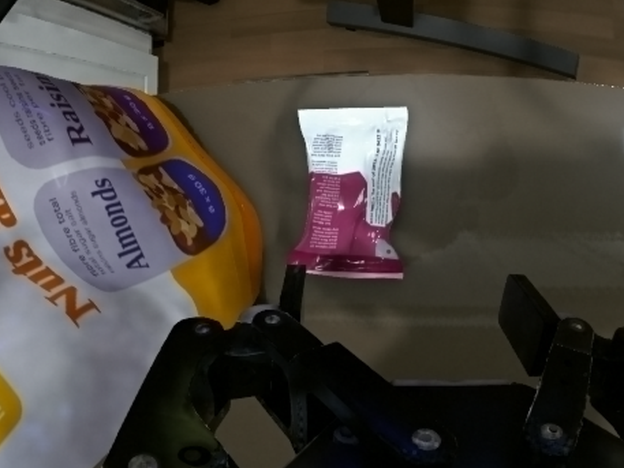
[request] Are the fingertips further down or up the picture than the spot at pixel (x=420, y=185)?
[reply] In the picture, the fingertips appear further down.
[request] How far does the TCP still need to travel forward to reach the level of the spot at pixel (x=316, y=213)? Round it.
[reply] It's 4in.
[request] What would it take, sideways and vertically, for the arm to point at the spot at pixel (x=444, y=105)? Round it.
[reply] 2in to the right and 2in up to line up with the spot at pixel (x=444, y=105).
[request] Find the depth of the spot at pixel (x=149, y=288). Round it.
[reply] Maybe 8in.
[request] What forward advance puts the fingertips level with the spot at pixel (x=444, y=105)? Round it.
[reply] Approximately 6in.
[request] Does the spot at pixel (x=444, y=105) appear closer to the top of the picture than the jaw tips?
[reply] Yes.
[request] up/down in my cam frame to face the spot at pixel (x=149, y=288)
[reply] Shift down.
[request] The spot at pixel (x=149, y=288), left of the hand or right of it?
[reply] Should be left.
